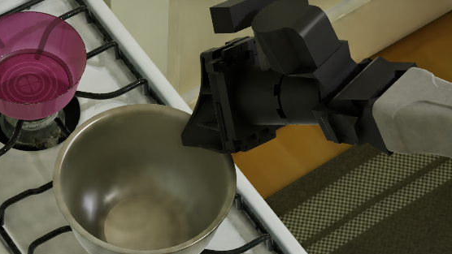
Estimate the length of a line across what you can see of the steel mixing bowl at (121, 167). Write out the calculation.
Actual span ≈ 17.5 cm
Edges: (79, 124), (205, 248)
Span in the image = √((205 − 79)² + (248 − 124)²) = 177 px
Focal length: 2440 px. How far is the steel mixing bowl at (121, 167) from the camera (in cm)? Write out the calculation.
Distance from the camera = focal length × actual span ÷ span in the image = 2440 × 17.5 ÷ 177 = 241.2 cm
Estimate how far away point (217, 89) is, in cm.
231.1
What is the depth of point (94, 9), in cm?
263.4
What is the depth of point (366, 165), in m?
3.623
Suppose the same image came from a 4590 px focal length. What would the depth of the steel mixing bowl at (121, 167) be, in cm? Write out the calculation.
Distance from the camera = focal length × actual span ÷ span in the image = 4590 × 17.5 ÷ 177 = 453.8 cm
